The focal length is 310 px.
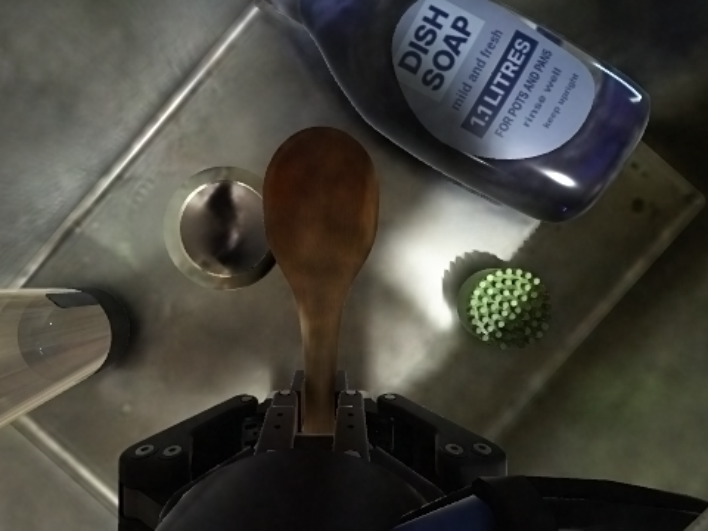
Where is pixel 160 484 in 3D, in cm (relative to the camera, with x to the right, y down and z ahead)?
(-6.3, 7.0, 9.3)

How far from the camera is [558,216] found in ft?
0.758

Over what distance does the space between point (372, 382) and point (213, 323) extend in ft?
0.476

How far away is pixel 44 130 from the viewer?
0.572ft

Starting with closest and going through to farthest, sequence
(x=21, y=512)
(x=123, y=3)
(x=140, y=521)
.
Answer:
(x=140, y=521) → (x=123, y=3) → (x=21, y=512)

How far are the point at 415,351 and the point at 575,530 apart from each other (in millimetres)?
214

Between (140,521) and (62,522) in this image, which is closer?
(140,521)

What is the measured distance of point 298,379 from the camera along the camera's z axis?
0.572 ft

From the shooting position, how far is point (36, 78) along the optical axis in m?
0.153

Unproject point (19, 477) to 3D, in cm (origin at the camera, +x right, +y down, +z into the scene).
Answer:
(-25.5, 16.1, 21.1)

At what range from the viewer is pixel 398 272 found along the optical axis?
0.865 ft

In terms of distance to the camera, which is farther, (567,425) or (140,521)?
(567,425)

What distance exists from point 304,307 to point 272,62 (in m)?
0.214

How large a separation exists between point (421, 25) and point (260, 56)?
0.441 ft

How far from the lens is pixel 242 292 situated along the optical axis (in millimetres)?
254

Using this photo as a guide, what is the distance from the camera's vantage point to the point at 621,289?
0.274 metres

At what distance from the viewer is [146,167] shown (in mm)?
245
